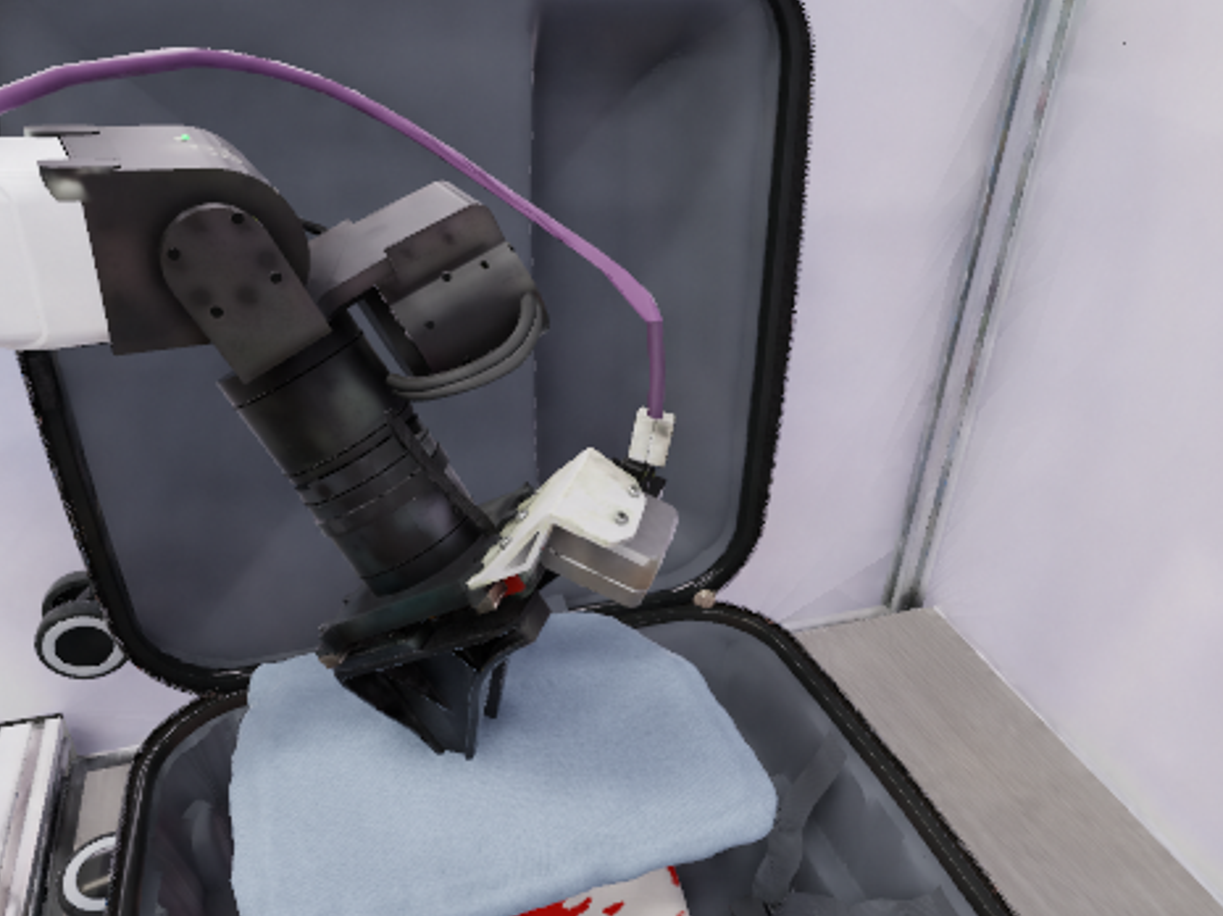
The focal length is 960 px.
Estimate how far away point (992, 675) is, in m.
0.810
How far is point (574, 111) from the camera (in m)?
0.565
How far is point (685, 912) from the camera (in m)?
0.569
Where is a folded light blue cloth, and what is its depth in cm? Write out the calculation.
Position in the image: (406, 827)
Endpoints: (232, 819), (741, 736)
Size in the image = √((741 - 232)² + (819 - 736)²) = 516 px
Physical size ≈ 24.7 cm
Distance = focal length · physical size / size in the image = 960 · 24.7 / 516 = 46.0 cm
